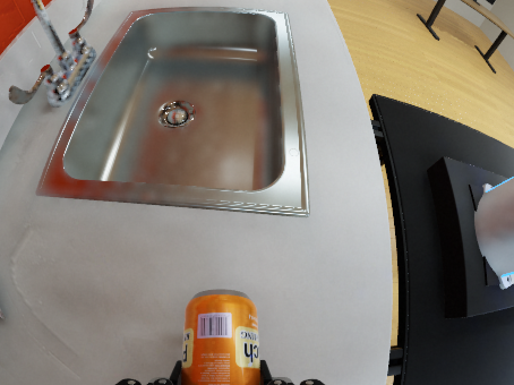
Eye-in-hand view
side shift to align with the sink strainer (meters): left 0.091
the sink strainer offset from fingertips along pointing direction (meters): 0.257
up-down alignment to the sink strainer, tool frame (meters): up 0.357
